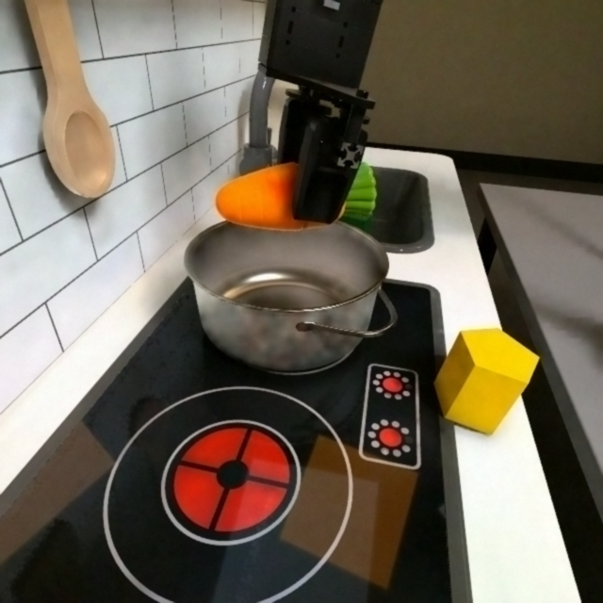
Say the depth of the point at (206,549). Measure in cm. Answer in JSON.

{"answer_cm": 16.4}

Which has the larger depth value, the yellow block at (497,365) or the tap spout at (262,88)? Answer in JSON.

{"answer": "tap spout"}

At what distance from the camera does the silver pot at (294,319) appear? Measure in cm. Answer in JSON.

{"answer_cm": 21.4}

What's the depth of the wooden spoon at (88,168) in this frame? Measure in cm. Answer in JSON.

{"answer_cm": 22.7}

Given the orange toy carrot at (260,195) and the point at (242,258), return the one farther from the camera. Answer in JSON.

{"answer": "point at (242,258)"}

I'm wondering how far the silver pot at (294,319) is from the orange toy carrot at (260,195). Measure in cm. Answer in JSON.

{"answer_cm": 6.7}

